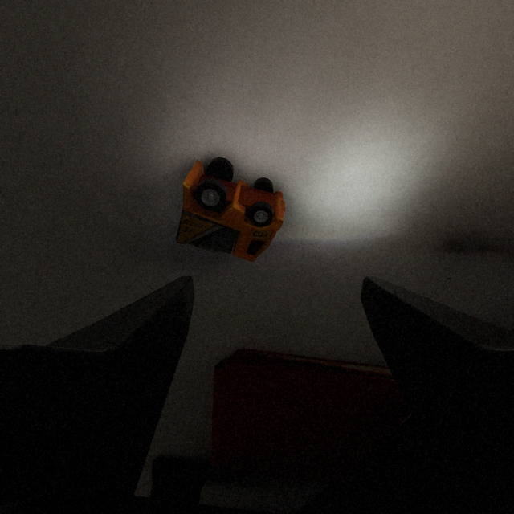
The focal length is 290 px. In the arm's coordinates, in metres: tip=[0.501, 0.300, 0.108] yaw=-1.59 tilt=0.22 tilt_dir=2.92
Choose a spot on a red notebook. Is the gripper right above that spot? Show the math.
Red notebook: at (259, 402)
Going straight down, the gripper lands at: (276, 225)
Offset right in the picture ~ -0.007 m
Offset up in the picture ~ -0.157 m
Picture right, in the arm's axes = (cos(yaw), sin(yaw)) = (cos(-1.59), sin(-1.59)) = (-0.019, -1.000)
Picture up, in the arm's axes = (-sin(yaw), cos(yaw)) = (1.000, -0.019)
Move = offset right * picture right + offset up * picture up = -0.007 * (-0.019, -1.000) + (-0.157) * (1.000, -0.019) = (-0.157, 0.010) m
Goal = tip + move = (0.501, 0.300) + (-0.157, 0.010) = (0.344, 0.310) m
Length of the move = sqrt((-0.157)**2 + 0.010**2) = 0.157 m
Lined up (within 0.02 m)? 0.157 >= 0.02, so no
